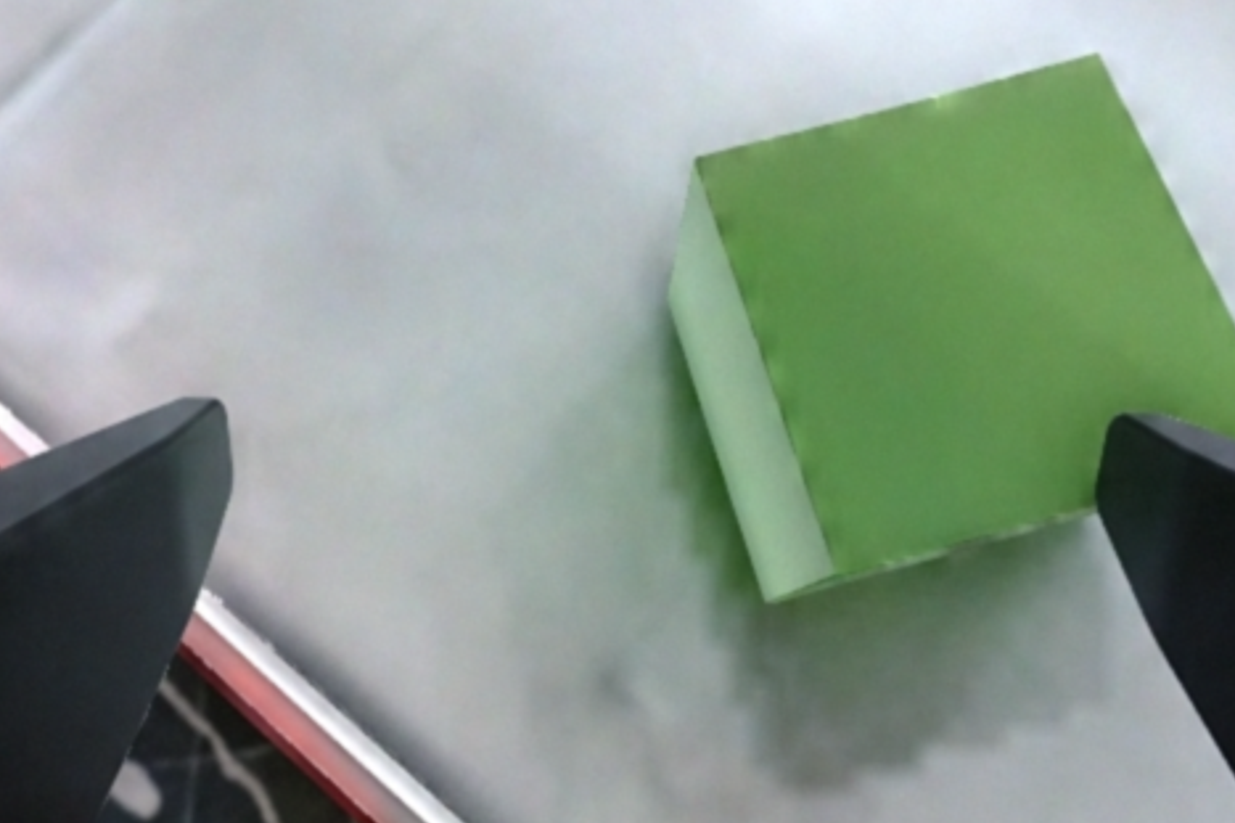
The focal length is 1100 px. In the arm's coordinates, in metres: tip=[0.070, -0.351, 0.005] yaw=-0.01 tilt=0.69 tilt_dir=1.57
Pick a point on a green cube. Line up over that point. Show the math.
Green cube: at (900, 276)
Spot straight below the gripper: (624, 552)
Error right in the picture: about 0.035 m
Error up in the picture: about 0.030 m
Picture right, in the arm's axes = (cos(yaw), sin(yaw)) = (cos(-0.01), sin(-0.01)) = (1.000, -0.010)
Picture up, in the arm's axes = (-sin(yaw), cos(yaw)) = (0.010, 1.000)
Move = error right * picture right + error up * picture up = 0.035 * (1.000, -0.010) + 0.030 * (0.010, 1.000) = (0.035, 0.030) m
Goal = tip + move = (0.070, -0.351) + (0.035, 0.030) = (0.105, -0.321) m
Distance to move = sqrt(0.035^2 + 0.030^2) = 0.046 m
Lined up already (within 0.02 m)? 0.046 >= 0.02, so no
